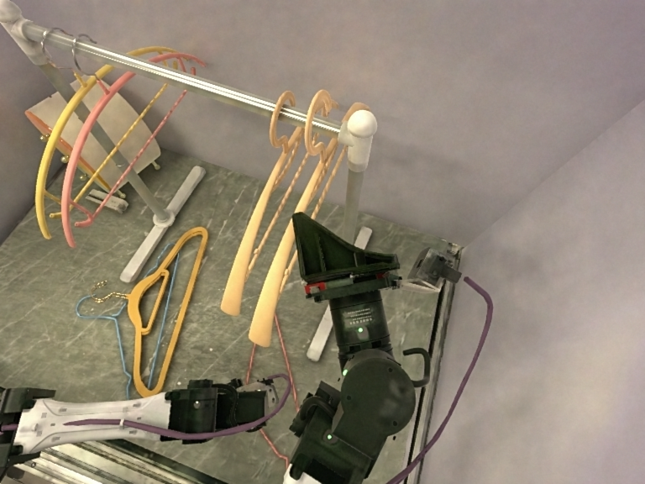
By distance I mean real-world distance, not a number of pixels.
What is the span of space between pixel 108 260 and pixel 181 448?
49.1 cm

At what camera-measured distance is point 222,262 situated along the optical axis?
88.4 centimetres

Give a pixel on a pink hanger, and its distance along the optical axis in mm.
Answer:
(68, 183), 477 mm

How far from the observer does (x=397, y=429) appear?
25.1cm

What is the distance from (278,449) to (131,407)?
367mm

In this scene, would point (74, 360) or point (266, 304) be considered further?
point (74, 360)

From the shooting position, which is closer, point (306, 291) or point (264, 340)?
point (306, 291)

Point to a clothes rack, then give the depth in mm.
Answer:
(216,87), 394 mm

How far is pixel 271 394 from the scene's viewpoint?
675mm

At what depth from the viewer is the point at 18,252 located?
868 millimetres

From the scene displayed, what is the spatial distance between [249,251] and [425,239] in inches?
25.03

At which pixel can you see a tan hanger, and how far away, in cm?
[272, 291], 38.5 cm

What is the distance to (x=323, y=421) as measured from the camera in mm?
327

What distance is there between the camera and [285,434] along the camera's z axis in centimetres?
73.1

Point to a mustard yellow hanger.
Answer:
(133, 304)

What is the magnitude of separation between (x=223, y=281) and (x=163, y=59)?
1.655 feet

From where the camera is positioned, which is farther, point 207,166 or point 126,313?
point 207,166

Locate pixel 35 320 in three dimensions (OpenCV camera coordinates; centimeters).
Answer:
(-68.0, 18.6, 80.2)

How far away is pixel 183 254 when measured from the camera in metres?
0.888

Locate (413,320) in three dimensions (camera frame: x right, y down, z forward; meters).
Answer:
(0.228, 0.197, 0.847)

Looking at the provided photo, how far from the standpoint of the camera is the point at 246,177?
99.6 cm
